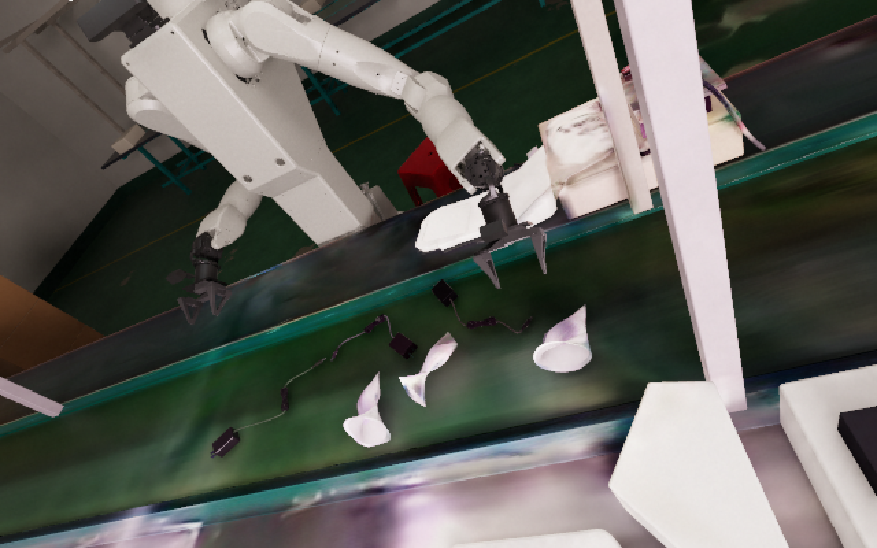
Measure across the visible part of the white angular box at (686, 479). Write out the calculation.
Actual size ~ 15.3 cm
Edge pixels: (625, 507), (745, 453)
Size in the image = sqrt((745 - 625)**2 + (507 - 453)**2) = 132 px
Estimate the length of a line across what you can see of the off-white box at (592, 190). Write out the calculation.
Actual size ~ 9.7 cm
Edge pixels: (584, 168), (599, 208)
Size in the image = sqrt((599 - 584)**2 + (208 - 168)**2) = 43 px
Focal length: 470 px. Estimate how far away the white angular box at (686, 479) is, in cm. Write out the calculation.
Distance = focal length * actual size / size in the image = 470 * 15.3 / 132 = 54.5 cm
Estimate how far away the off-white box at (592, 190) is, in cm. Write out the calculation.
Distance = focal length * actual size / size in the image = 470 * 9.7 / 43 = 106.0 cm
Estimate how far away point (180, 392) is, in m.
1.414
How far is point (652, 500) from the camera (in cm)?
56.0
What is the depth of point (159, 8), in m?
1.162
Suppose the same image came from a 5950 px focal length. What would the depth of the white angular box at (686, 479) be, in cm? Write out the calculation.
Distance = focal length * actual size / size in the image = 5950 * 15.3 / 132 = 689.7 cm
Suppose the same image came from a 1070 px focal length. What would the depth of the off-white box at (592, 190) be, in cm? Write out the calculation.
Distance = focal length * actual size / size in the image = 1070 * 9.7 / 43 = 241.4 cm
